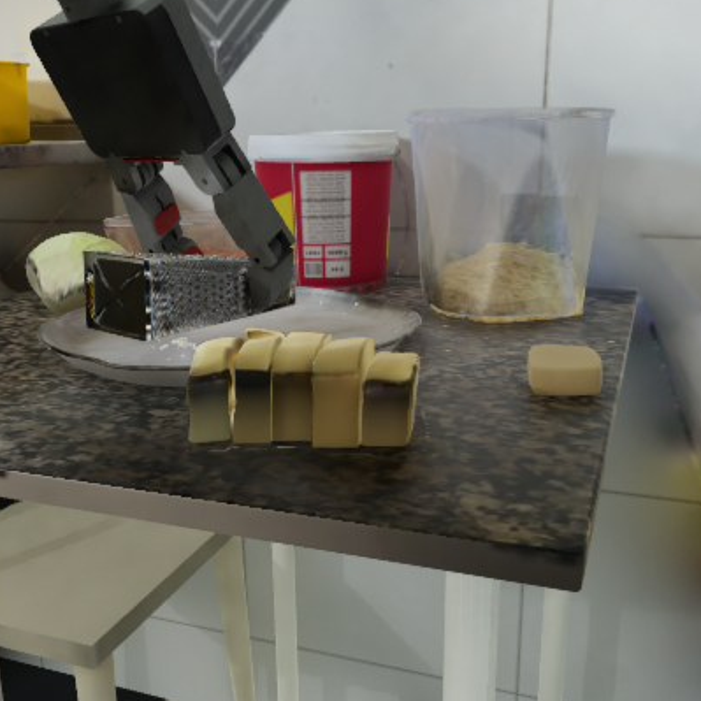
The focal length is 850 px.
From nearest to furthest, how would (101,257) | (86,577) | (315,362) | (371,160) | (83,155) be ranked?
(315,362), (101,257), (371,160), (86,577), (83,155)

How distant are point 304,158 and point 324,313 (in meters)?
0.191

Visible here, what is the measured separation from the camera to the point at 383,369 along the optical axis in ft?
1.702

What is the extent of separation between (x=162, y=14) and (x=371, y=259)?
480 millimetres

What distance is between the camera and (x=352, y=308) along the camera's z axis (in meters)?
0.907

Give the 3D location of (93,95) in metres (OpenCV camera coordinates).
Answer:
(-0.203, -0.201, 0.675)

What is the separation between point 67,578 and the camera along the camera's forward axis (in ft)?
3.521

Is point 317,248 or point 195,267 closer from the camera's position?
point 195,267

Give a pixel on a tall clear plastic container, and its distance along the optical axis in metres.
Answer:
(494, 169), 0.797 metres

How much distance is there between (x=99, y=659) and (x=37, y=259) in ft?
1.480

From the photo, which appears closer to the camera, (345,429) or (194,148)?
(345,429)

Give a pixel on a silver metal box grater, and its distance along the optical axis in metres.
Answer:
(146, 294), 0.660 metres

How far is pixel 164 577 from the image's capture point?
1.073 metres

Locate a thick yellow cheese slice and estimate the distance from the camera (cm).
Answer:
(343,385), 51.5 cm

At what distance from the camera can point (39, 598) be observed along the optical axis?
102.8 cm

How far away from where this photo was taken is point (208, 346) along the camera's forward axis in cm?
55.5

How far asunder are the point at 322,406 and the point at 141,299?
0.226m

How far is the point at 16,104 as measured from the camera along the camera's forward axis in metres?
1.174

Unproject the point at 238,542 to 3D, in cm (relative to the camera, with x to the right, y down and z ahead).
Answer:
(-16.9, 28.7, 126.5)

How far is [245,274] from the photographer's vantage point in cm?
74.5
